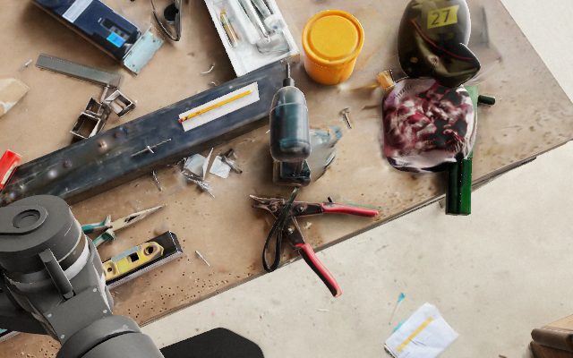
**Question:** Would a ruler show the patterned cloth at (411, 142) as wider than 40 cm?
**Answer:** No

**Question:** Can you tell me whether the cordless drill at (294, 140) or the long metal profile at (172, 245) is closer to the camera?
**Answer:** The cordless drill

